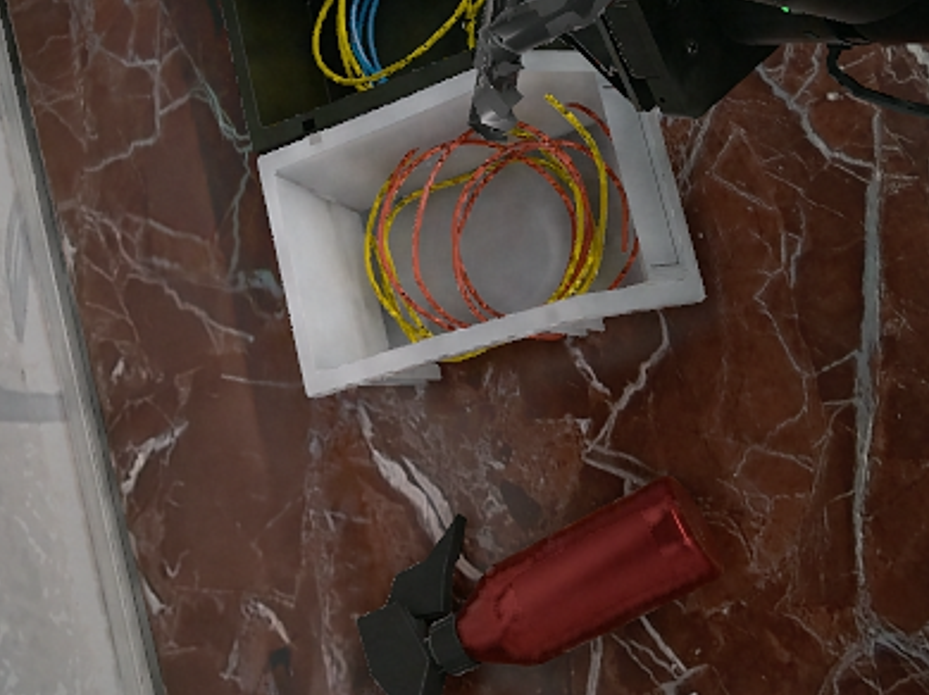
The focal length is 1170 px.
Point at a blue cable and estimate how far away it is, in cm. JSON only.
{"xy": [370, 34], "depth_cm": 62.0}
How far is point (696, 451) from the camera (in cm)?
54.5
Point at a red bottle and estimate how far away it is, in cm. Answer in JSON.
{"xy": [591, 558], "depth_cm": 51.1}
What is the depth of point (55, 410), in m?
0.719
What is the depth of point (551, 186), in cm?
57.8
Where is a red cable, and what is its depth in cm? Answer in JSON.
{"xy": [451, 143], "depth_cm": 54.5}
